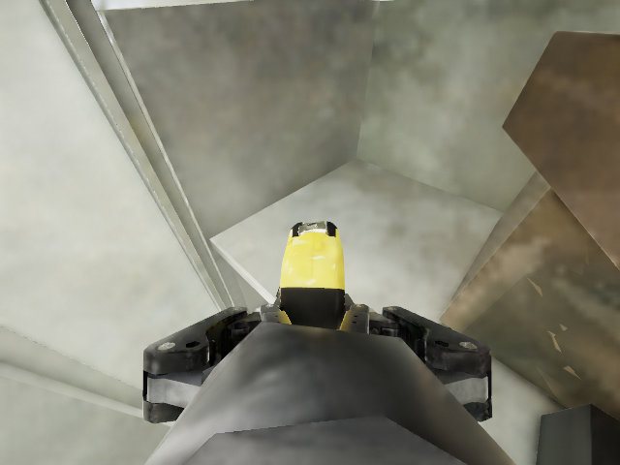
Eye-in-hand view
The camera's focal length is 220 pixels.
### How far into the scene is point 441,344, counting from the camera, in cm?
9.4 cm.

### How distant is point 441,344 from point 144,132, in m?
0.292 m.

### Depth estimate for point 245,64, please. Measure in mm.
281 mm.

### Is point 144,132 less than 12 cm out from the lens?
No.

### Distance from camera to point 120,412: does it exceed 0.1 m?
Yes.

